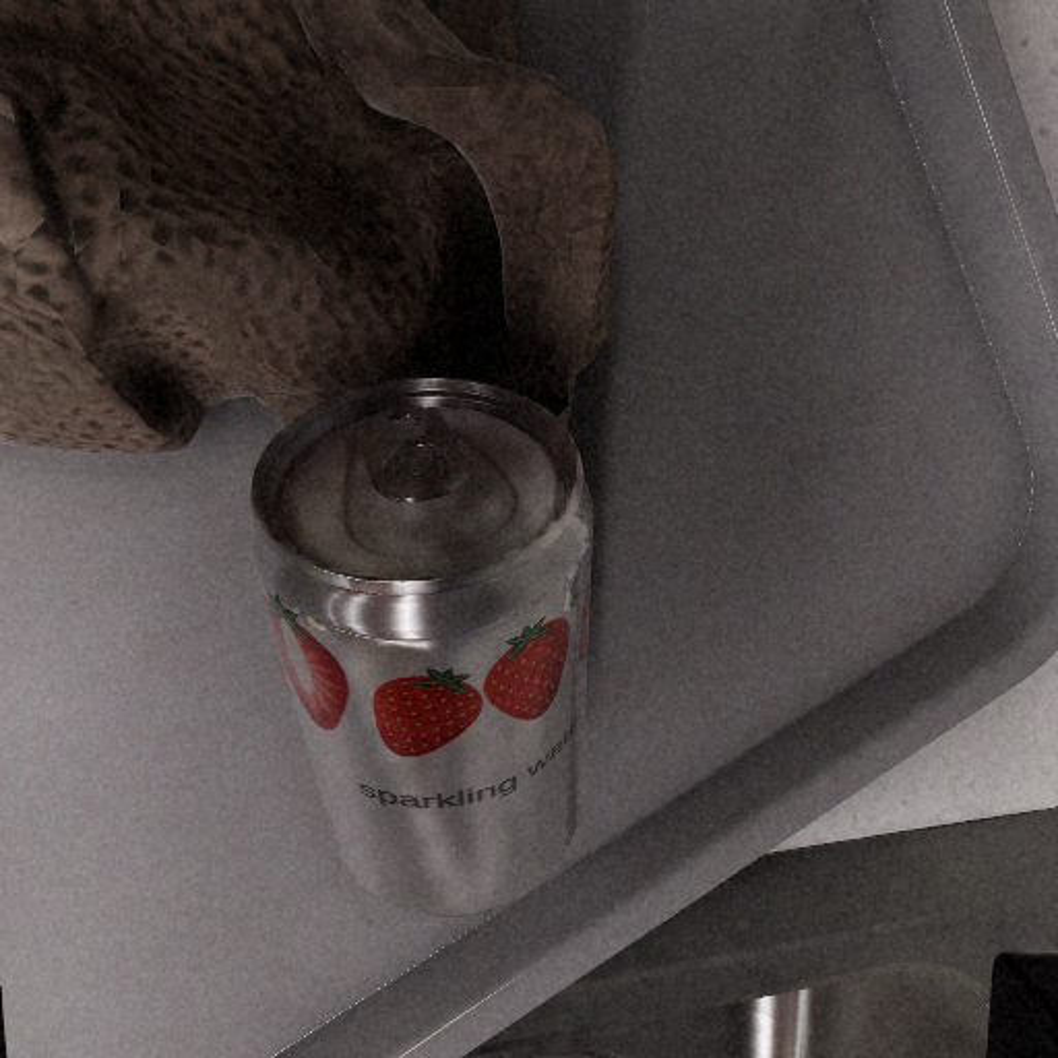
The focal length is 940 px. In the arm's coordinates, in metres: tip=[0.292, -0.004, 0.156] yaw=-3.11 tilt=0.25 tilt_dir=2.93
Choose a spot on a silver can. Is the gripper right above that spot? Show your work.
Silver can: at (465, 800)
Where the gripper would land: (414, 712)
Gap right in the image ≈ 0.010 m
Gap up in the image ≈ -0.022 m
Image right, in the arm's axes = (cos(yaw), sin(yaw)) = (cos(-3.11), sin(-3.11)) = (-1.000, -0.032)
Image up, in the arm's axes = (-sin(yaw), cos(yaw)) = (0.032, -1.000)
Move = gap right * image right + gap up * image up = 0.010 * (-1.000, -0.032) + (-0.022) * (0.032, -1.000) = (-0.011, 0.022) m
New position = tip + move = (0.292, -0.004) + (-0.011, 0.022) = (0.281, 0.018) m
Distance to move = sqrt((-0.011)^2 + 0.022^2) = 0.025 m
Lined up (within 0.02 m)? 0.025 >= 0.02, so no
